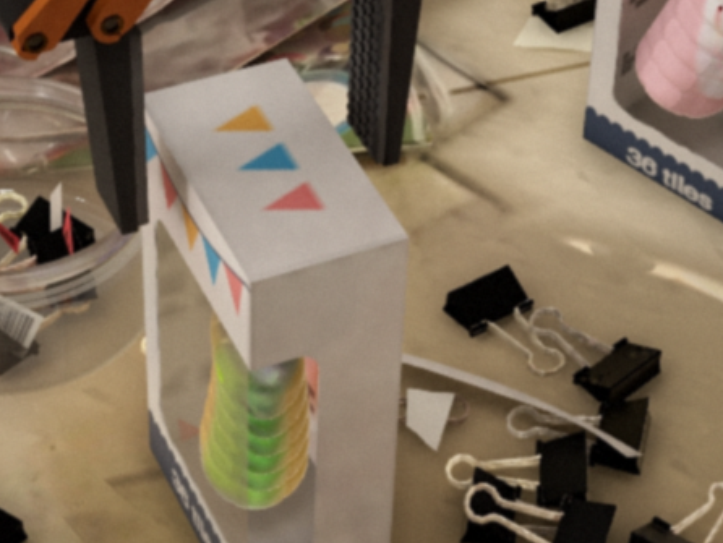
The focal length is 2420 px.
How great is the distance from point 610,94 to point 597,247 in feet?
0.184

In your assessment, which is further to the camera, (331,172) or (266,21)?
(266,21)

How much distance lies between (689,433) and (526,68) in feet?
0.621

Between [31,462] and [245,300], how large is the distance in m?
0.159

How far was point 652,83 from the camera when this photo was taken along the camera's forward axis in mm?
826

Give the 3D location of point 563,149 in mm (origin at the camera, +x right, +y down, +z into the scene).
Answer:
(72, -43, 861)

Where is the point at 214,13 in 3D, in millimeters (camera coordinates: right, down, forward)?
(-53, -93, 880)

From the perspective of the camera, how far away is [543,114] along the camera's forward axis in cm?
87.6

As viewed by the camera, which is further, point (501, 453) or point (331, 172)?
point (501, 453)

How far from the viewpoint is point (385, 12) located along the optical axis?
62.4 cm

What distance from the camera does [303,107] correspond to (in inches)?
25.66

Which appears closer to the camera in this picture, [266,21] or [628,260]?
[628,260]

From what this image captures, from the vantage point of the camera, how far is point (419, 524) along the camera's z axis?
72.8 centimetres

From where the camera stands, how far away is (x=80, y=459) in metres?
0.743

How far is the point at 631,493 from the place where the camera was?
741 millimetres

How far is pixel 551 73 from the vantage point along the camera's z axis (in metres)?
0.894

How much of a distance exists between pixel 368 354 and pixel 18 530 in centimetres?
14.3
